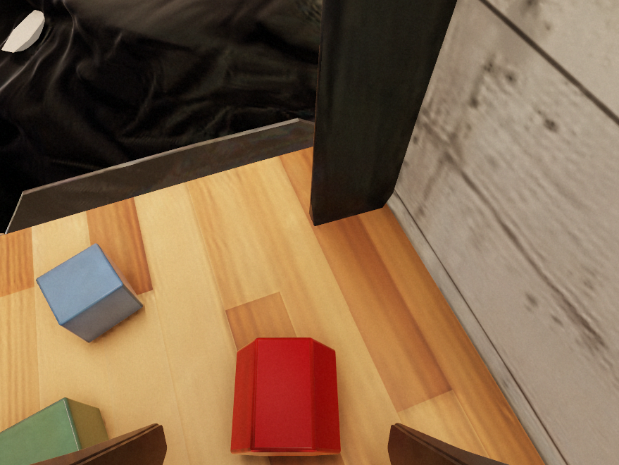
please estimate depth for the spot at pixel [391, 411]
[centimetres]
17.6
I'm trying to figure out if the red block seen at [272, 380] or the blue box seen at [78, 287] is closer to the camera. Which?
red block
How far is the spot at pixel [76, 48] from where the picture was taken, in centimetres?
31.0
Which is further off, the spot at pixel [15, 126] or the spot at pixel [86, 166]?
spot at pixel [86, 166]
